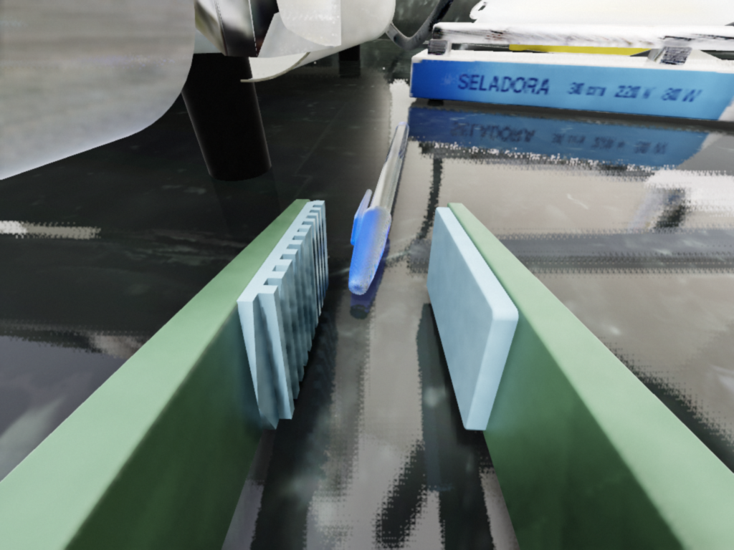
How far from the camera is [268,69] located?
16.3 centimetres

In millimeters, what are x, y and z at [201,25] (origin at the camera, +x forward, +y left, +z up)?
(69, 36, 54)

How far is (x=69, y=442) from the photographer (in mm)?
23

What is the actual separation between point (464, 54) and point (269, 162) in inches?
7.43

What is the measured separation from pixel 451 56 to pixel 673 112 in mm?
150

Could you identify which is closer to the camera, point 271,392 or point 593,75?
point 271,392

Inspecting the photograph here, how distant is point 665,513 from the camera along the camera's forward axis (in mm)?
19

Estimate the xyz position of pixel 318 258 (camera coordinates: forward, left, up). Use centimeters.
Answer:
(7.4, 1.1, 0.4)

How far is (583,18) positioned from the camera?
385 millimetres

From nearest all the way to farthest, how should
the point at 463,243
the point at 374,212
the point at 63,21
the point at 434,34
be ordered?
the point at 63,21
the point at 463,243
the point at 374,212
the point at 434,34

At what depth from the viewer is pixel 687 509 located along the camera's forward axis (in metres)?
0.019

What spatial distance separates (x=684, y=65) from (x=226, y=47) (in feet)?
0.909

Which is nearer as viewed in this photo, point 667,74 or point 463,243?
point 463,243

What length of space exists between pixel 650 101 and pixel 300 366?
10.97 inches

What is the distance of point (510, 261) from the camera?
50 mm

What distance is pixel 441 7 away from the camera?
1.100ft

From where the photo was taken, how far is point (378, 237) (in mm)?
98

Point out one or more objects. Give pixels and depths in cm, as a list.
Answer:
- black hose (418,40): 37.8 cm
- pen (385,191): 12.2 cm
